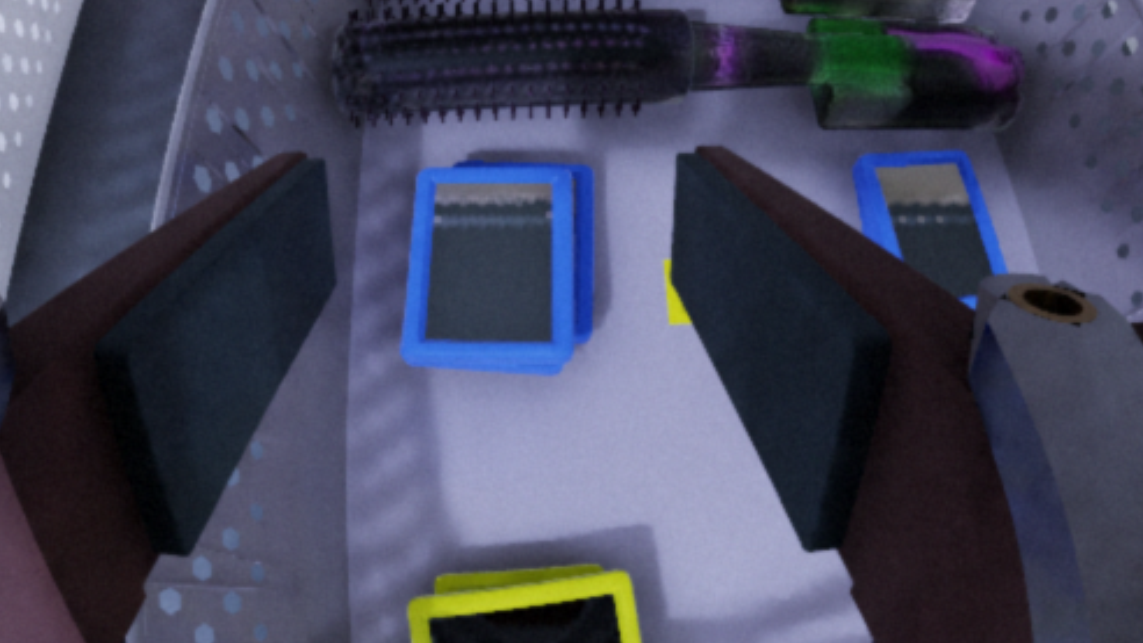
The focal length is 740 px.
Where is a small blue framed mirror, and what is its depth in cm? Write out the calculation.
Pixel: (463, 256)
Opposite edges: (408, 265), (573, 265)
Apparent size = 573 - 408 = 165 px
Real size ≈ 4.1 cm
Distance = focal length · real size / apparent size = 740 · 4.1 / 165 = 18.4 cm
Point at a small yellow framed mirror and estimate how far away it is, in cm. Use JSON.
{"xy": [568, 641], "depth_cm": 15.2}
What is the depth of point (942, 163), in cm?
20.5
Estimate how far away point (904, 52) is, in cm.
20.9
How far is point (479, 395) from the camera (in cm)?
19.2
